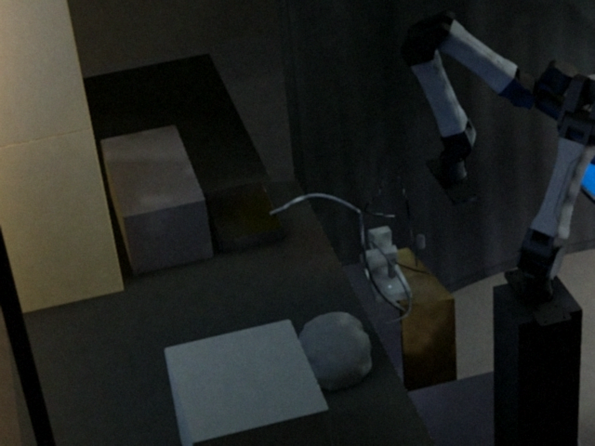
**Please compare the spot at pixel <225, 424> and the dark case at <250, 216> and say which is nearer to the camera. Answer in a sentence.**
Depth-wise, of the spot at pixel <225, 424> and the dark case at <250, 216>, the nearer is the spot at pixel <225, 424>.

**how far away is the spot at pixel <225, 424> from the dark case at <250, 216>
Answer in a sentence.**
The actual distance between the dark case at <250, 216> and the spot at pixel <225, 424> is close to 3.1 ft.

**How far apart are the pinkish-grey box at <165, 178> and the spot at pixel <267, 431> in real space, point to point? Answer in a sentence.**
The distance of the pinkish-grey box at <165, 178> from the spot at pixel <267, 431> is about 3.2 ft.

